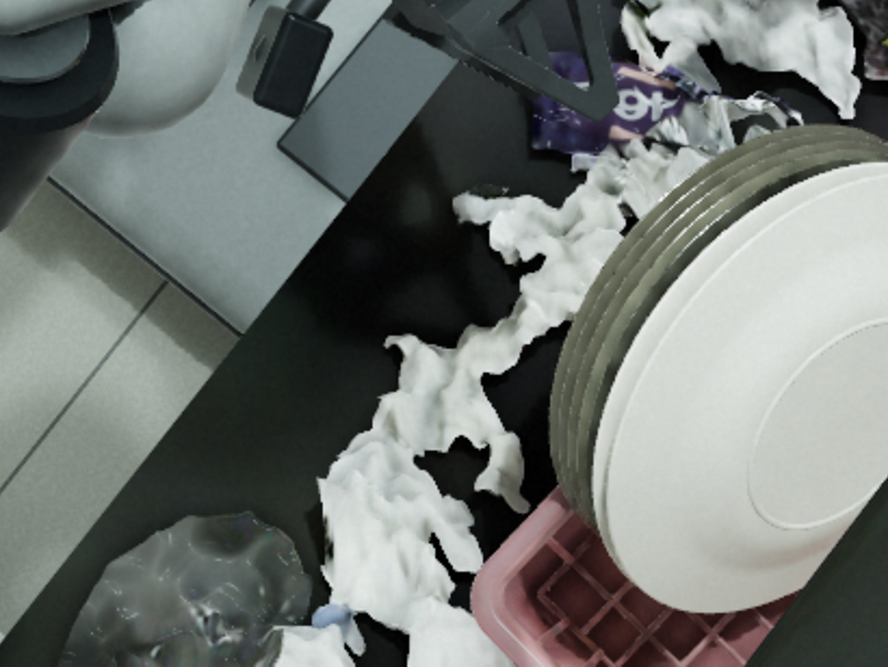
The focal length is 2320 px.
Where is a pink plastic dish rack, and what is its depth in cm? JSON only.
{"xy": [510, 644], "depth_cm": 111.2}
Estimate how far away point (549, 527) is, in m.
1.119
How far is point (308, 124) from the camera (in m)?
1.923
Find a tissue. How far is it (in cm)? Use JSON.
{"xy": [451, 399], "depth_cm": 123.0}
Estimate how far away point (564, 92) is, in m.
0.973
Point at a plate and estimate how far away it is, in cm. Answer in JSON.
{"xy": [646, 221], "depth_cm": 105.4}
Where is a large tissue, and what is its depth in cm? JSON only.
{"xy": [362, 535], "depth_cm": 120.4}
